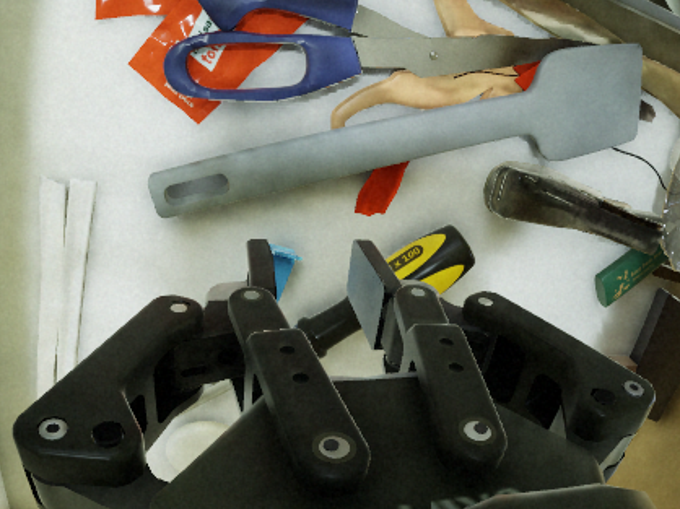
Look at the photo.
Comparing the point at (623, 163) with the white strip at (85, 210), the object at greater depth is the point at (623, 163).
In camera coordinates, the point at (391, 506) has a depth of 72mm.
The distance between the lens and the point at (667, 382) is 355mm.
Depth comparison of the point at (106, 60) and the point at (516, 101): the farther is the point at (516, 101).
Seen from the camera, the point at (640, 340) lies at a depth of 329mm.
The z-distance from the camera to the point at (153, 43) is 178mm.
